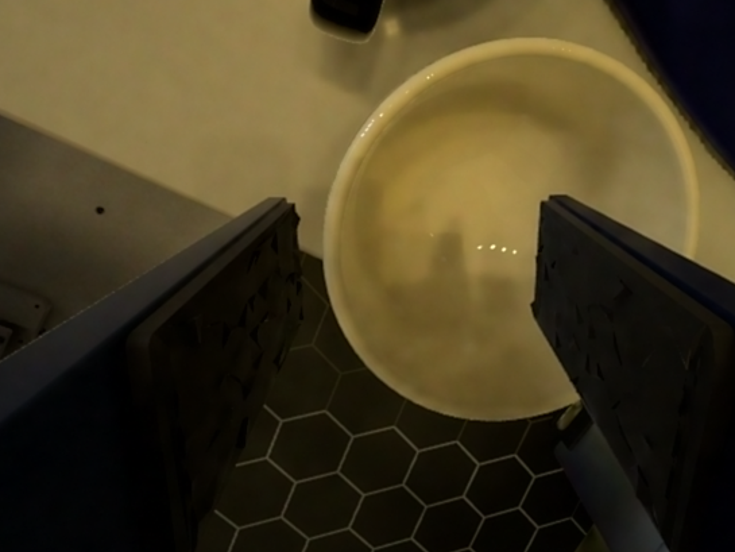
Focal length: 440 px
how far away is the surface at 577,108 from the camera in this shot
Report lengths in mm.
Answer:
About 120 millimeters.
What's the camera's distance to the surface at 724,451, in mm?
Answer:
Roughly 39 millimeters from the viewpoint.
Is distance camera to the surface at 328,481 smaller than 900 millimeters?
Answer:
no
